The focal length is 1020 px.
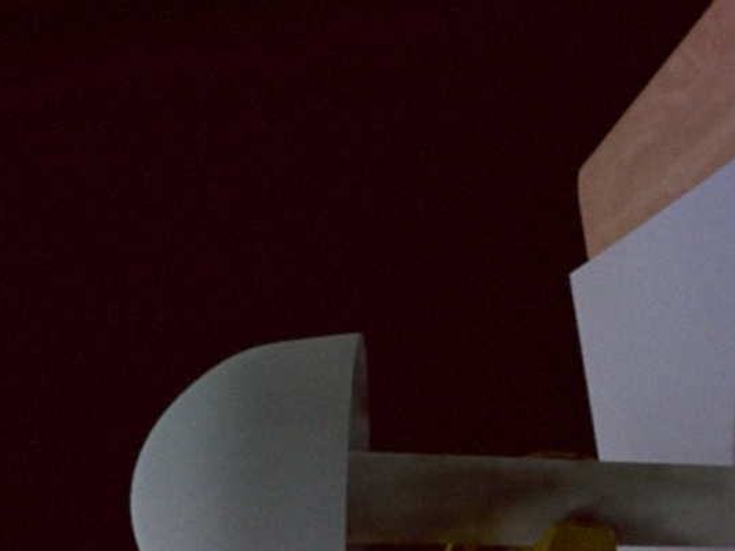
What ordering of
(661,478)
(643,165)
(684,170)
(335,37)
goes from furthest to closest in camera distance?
(335,37) > (643,165) > (684,170) > (661,478)

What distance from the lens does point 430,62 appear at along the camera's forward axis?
1.885m

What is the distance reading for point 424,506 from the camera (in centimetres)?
26.0

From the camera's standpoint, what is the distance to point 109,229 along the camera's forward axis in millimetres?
1897

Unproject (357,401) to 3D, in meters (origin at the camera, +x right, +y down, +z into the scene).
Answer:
(-0.003, 0.039, 0.312)

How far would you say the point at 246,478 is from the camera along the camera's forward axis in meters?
0.235

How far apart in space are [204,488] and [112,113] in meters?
1.744

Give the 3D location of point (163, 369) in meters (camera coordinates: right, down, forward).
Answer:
(-0.380, 0.176, 1.891)

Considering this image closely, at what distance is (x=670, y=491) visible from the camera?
25.8 centimetres

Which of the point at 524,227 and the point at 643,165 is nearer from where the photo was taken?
the point at 643,165

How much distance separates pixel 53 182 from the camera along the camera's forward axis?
1.899 m

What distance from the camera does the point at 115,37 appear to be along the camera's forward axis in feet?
6.170

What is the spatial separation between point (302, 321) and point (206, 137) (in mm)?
388

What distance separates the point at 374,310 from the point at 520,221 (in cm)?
31.8

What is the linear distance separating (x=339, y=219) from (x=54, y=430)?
2.160 feet

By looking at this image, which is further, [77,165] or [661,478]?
[77,165]

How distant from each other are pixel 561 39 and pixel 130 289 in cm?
92.7

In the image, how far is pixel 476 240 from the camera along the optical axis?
1.893 metres

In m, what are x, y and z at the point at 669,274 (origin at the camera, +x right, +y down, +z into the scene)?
(0.193, 0.000, 0.654)

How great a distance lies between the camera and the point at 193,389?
0.264 meters

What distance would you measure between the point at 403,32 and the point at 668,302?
1.307m

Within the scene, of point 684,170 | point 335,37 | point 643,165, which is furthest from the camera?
point 335,37

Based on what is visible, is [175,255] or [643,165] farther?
[175,255]
